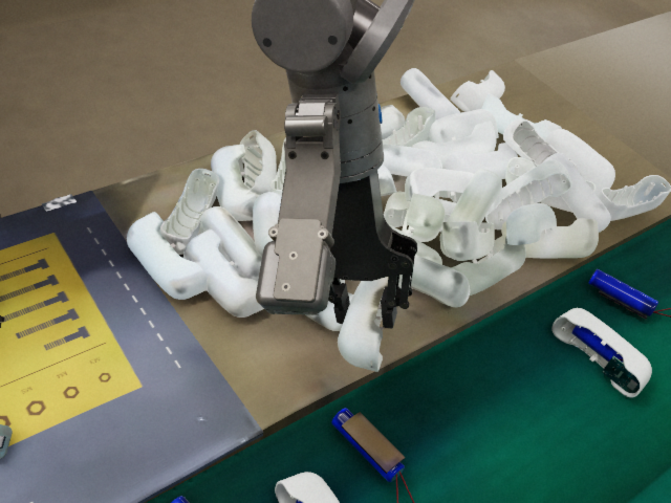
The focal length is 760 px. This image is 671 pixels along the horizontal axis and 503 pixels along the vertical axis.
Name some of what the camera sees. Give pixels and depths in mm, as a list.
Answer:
- white casing (201, 200): 766 mm
- battery (384, 458): 590 mm

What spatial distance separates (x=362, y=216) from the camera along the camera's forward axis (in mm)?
546

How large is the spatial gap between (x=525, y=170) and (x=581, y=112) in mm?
199

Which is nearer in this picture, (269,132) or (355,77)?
(355,77)

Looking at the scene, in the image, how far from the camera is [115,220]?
2.412ft

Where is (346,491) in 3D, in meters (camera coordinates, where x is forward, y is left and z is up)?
(0.588, -0.009, -0.186)

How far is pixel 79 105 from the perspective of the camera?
202.6 centimetres

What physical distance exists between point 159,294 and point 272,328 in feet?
0.346

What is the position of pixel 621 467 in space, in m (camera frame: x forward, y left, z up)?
(0.641, -0.241, -0.183)

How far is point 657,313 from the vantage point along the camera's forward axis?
76.3 centimetres

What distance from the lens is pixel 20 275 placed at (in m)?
0.672

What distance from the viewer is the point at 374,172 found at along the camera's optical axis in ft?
1.771

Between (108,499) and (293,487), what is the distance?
13.3cm

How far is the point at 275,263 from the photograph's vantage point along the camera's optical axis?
0.457 meters

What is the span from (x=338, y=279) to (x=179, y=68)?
1750 mm

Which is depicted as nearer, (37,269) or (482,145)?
(37,269)

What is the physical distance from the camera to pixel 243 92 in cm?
217.9
